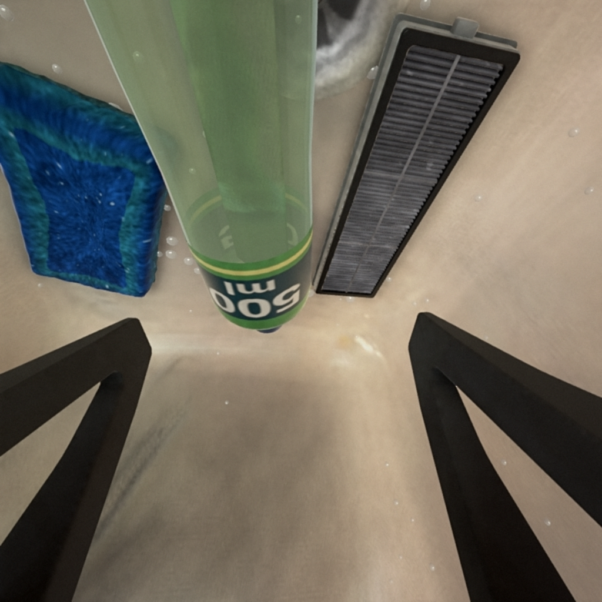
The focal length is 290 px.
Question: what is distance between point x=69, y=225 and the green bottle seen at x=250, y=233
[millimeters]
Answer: ~105mm

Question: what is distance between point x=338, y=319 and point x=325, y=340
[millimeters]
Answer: ~27mm

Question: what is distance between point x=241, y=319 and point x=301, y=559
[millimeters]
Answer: ~175mm

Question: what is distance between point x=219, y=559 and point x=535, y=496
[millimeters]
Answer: ~186mm

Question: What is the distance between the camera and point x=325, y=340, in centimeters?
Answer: ~27.2cm

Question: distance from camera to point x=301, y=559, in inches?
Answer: ~7.8in

